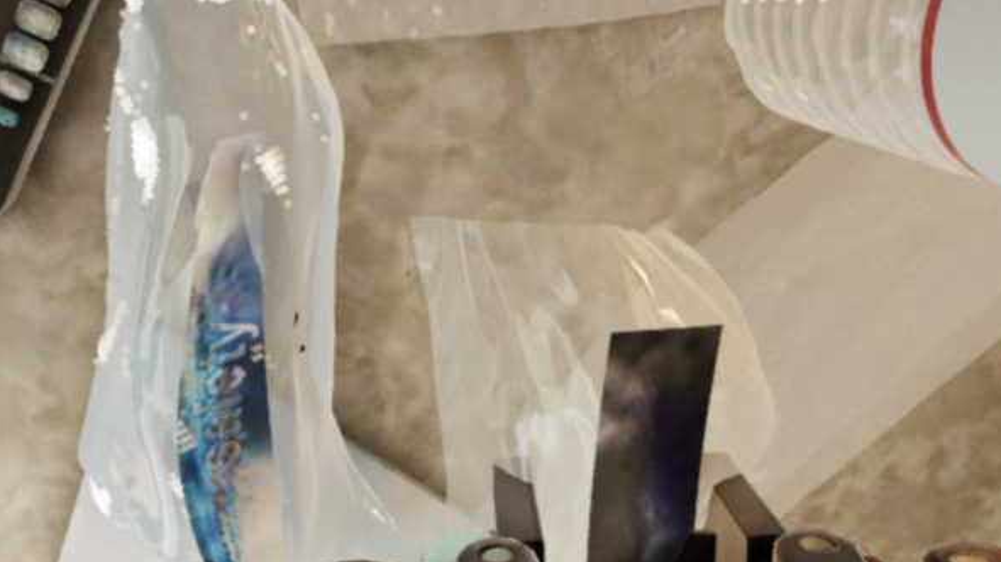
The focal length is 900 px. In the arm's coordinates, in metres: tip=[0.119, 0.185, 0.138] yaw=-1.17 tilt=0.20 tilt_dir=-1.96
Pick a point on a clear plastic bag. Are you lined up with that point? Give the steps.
Clear plastic bag: pixel (266, 508)
Where the gripper would land: (500, 302)
Error right in the picture ≈ -0.071 m
Error up in the picture ≈ -0.027 m
Picture right, in the arm's axes = (cos(yaw), sin(yaw)) = (cos(-1.17), sin(-1.17)) = (0.390, -0.921)
Picture up, in the arm's axes = (-sin(yaw), cos(yaw)) = (0.921, 0.390)
Move = error right × picture right + error up × picture up = -0.071 × (0.390, -0.921) + (-0.027) × (0.921, 0.390) = (-0.053, 0.055) m
Goal = tip + move = (0.119, 0.185) + (-0.053, 0.055) = (0.066, 0.240) m
Length of the move = √((-0.053)² + 0.055²) = 0.076 m
Lined up (within 0.02 m)? 0.076 ≥ 0.02, so no
